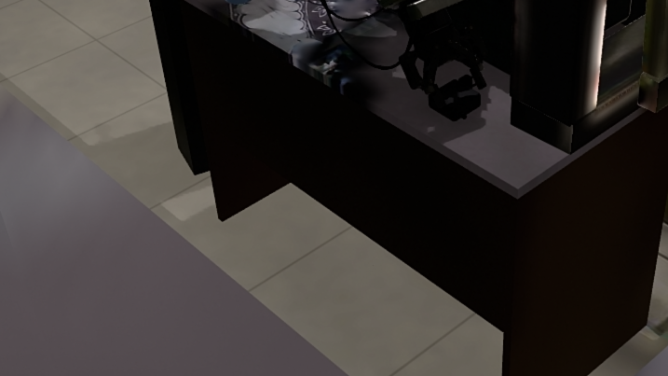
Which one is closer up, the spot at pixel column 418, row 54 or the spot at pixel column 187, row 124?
The spot at pixel column 418, row 54.
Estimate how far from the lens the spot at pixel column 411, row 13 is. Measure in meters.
Somewhere near 1.6 metres.
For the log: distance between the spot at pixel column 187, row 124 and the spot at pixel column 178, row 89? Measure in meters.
Around 0.1 metres.
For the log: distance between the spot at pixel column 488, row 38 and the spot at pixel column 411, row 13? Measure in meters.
Looks like 0.2 metres.
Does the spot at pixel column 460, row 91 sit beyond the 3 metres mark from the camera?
no
